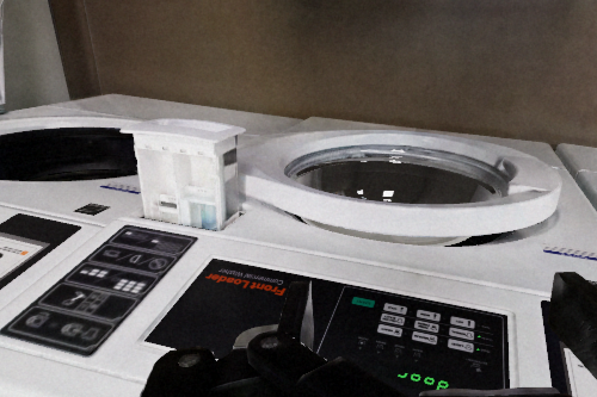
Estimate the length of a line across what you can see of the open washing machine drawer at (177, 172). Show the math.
Physical size ≈ 13.1 cm
Opposite edges: (137, 169), (237, 177)
Apparent size = sqrt((237 - 137)^2 + (177 - 169)^2) = 100 px
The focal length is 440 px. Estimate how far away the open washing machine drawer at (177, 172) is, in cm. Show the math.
Distance = focal length * physical size / apparent size = 440 * 13.1 / 100 = 57.6 cm
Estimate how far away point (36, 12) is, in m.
1.286
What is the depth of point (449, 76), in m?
1.235
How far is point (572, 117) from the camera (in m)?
1.198
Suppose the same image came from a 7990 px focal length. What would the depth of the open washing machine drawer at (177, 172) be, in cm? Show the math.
Distance = focal length * physical size / apparent size = 7990 * 13.1 / 100 = 1046.7 cm
